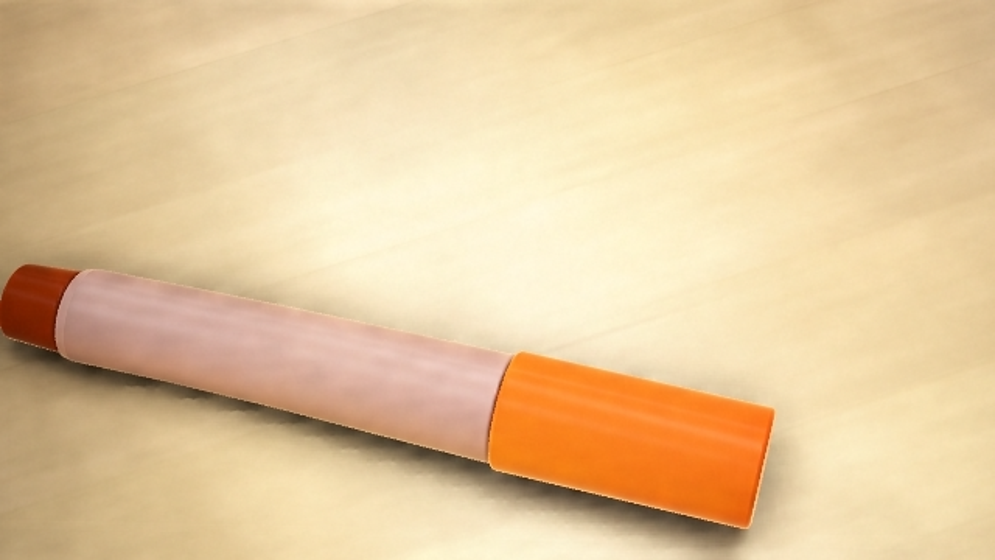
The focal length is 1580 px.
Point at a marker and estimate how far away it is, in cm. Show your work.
Position in the image: (395, 381)
Edge pixels: (240, 399), (263, 301)
Size in the image = √((263 - 240)² + (399 - 301)²) = 101 px
Physical size ≈ 1.6 cm
Distance from the camera = focal length · physical size / size in the image = 1580 · 1.6 / 101 = 25.0 cm
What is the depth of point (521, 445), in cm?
23.6
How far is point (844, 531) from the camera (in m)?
0.243
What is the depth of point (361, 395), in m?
0.244
